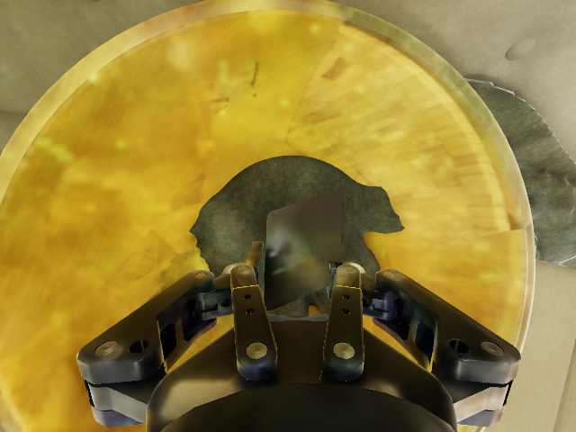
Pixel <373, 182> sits 0.228 m from the camera.
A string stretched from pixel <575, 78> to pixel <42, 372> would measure 0.393 m.
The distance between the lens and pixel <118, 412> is 0.083 m.
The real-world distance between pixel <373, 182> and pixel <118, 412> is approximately 0.214 m.
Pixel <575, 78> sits 0.203 m from the camera.
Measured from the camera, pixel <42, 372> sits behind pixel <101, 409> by 0.044 m.
